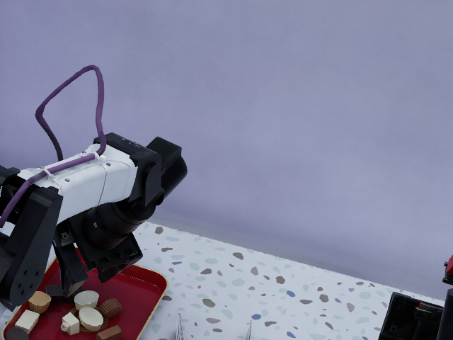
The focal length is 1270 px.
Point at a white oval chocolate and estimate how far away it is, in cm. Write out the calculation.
Location: (86, 302)
Opposite edges: (75, 302), (98, 297)
Size in the image = √((98 − 75)² + (302 − 297)²) = 24 px
Physical size ≈ 3.3 cm
Depth = focal length × physical size / size in the image = 1270 × 3.3 / 24 = 174.6 cm
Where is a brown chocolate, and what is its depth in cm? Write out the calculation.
Location: (108, 309)
Opposite edges: (103, 315), (117, 301)
Size in the image = √((117 − 103)² + (315 − 301)²) = 20 px
Physical size ≈ 2.8 cm
Depth = focal length × physical size / size in the image = 1270 × 2.8 / 20 = 177.8 cm
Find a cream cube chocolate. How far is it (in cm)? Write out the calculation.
Location: (69, 324)
Opposite edges: (62, 318), (77, 332)
Size in the image = √((77 − 62)² + (332 − 318)²) = 21 px
Physical size ≈ 2.9 cm
Depth = focal length × physical size / size in the image = 1270 × 2.9 / 21 = 175.4 cm
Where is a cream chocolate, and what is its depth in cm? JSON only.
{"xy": [24, 321], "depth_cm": 168.8}
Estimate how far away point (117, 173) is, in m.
1.468
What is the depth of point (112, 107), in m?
1.892
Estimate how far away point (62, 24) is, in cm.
184.0
